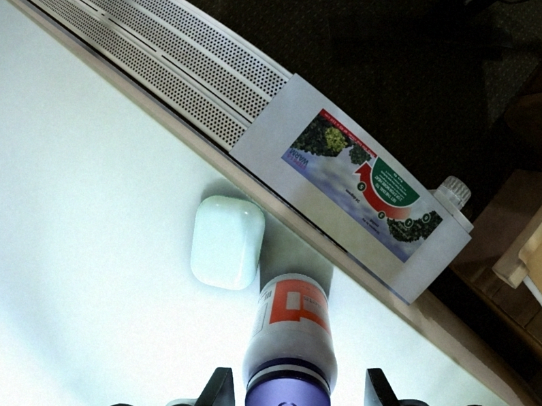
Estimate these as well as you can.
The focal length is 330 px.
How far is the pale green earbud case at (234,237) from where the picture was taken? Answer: 19.6 centimeters
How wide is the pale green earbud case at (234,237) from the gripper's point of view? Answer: 4.4 centimeters
